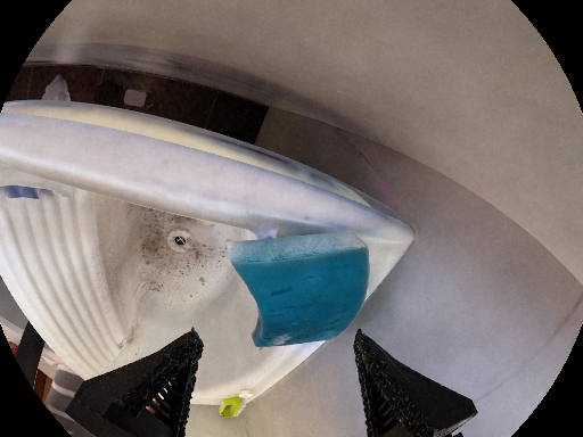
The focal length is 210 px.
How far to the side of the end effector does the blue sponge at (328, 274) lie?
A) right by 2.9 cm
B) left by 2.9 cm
A)
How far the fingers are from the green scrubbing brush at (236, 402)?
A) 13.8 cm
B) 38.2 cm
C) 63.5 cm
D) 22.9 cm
B)
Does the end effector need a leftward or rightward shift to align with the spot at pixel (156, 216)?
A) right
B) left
B)
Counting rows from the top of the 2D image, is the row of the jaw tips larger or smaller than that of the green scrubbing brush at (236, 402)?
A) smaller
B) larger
A)
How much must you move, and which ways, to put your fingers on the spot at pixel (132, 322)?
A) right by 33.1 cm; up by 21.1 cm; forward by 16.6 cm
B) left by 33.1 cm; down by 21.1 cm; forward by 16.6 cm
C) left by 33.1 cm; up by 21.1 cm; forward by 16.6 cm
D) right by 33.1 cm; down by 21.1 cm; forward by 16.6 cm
B)
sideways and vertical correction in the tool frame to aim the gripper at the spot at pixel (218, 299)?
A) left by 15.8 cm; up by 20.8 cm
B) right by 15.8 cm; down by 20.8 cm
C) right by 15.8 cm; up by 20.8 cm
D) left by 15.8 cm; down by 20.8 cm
D)
